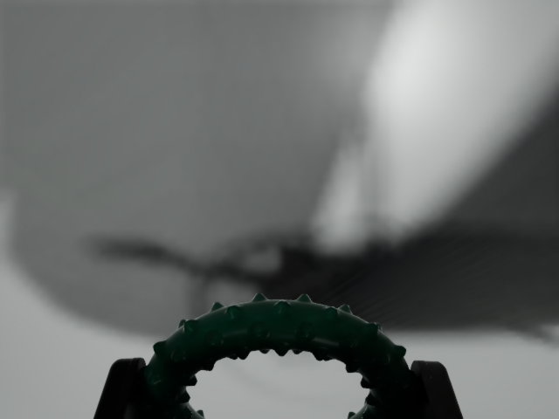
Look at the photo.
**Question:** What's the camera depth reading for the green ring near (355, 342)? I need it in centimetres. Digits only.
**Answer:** 8.7

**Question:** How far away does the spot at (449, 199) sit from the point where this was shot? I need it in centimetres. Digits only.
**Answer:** 20.1

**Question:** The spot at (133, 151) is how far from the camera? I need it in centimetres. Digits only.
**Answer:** 18.8

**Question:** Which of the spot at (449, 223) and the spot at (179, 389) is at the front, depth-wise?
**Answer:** spot at (179, 389)

